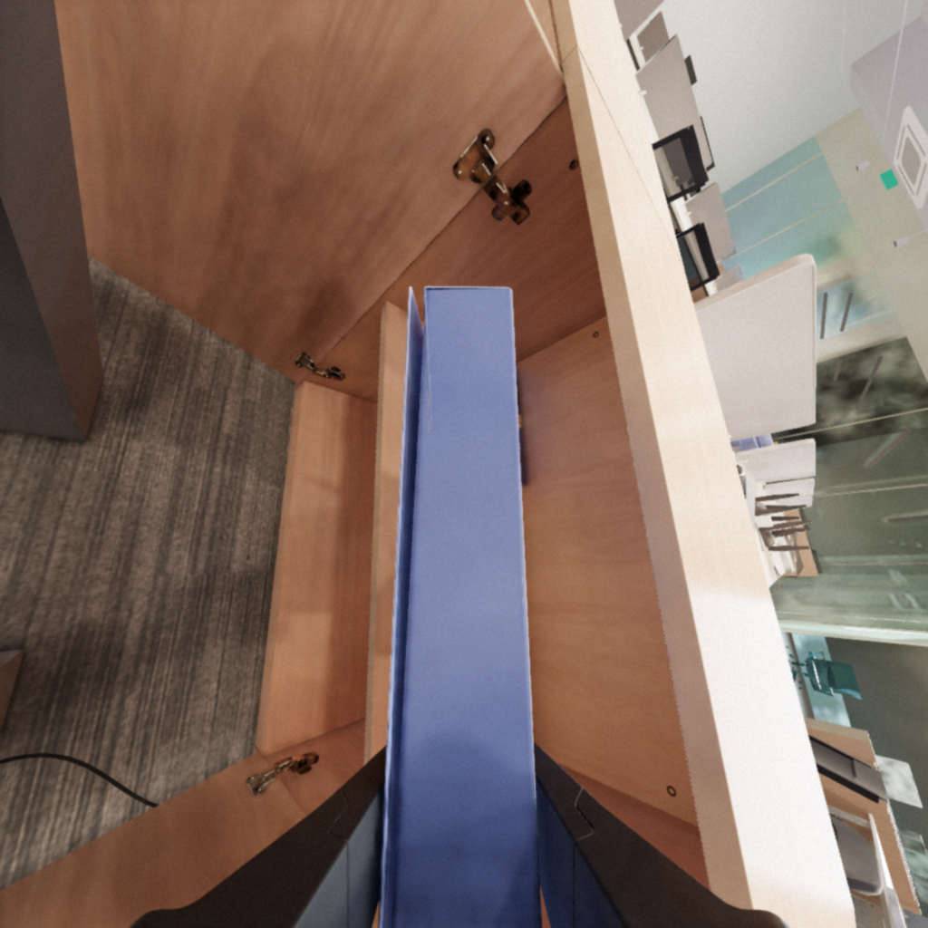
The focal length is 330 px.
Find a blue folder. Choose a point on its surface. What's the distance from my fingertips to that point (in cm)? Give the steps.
Where the fingertips would meet: pixel (467, 741), depth ≈ 11.9 cm
Blue folder: pixel (475, 758), depth ≈ 8.7 cm
Forward = object depth − fingertip depth = 8.7 − 11.9 = -3.2 cm
Right of the fingertips ≈ 0.2 cm
Down from the fingertips ≈ -2.3 cm
Straight-line distance = √(forward² + right² + down²) = √((-3.2)² + 0.2² + (-2.3)²) = 3.9 cm
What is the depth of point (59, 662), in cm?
56.6
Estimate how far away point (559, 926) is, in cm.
7.6
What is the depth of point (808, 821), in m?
0.30
